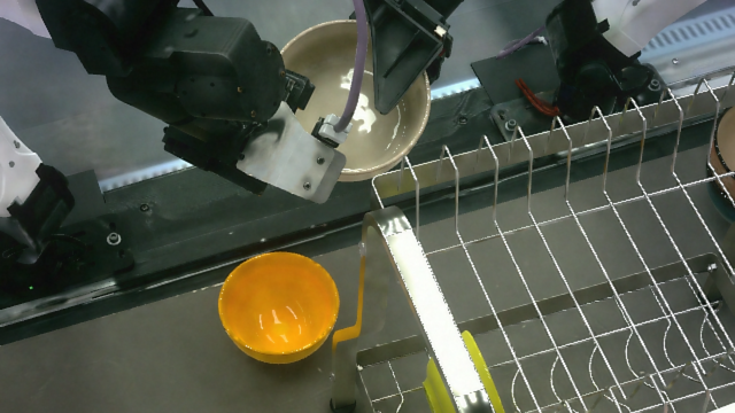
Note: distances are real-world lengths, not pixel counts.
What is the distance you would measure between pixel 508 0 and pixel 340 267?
0.419 metres

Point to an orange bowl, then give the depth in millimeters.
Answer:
(275, 308), 1300 millimeters

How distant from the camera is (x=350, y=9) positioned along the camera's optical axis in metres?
1.550

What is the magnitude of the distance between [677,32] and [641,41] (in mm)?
222

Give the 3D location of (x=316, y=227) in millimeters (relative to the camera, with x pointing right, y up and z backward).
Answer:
(-52, -22, -1375)

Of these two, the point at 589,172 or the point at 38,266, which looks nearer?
the point at 38,266

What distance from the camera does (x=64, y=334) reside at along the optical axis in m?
1.292

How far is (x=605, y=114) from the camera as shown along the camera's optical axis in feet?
4.707

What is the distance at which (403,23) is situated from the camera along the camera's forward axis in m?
1.183

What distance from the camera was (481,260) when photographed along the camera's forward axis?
1.355 m

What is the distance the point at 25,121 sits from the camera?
4.727 feet

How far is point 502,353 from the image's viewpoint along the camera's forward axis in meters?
1.293

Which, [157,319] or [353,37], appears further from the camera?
[157,319]

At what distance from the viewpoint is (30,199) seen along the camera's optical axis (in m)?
1.191

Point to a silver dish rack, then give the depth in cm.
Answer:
[442,341], 81.7 cm

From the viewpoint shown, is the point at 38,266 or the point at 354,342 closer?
the point at 354,342

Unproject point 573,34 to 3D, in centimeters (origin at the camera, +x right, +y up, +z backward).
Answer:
(20.6, 17.1, -134.5)

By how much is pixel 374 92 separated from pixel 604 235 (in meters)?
0.337

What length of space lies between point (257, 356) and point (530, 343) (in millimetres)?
267
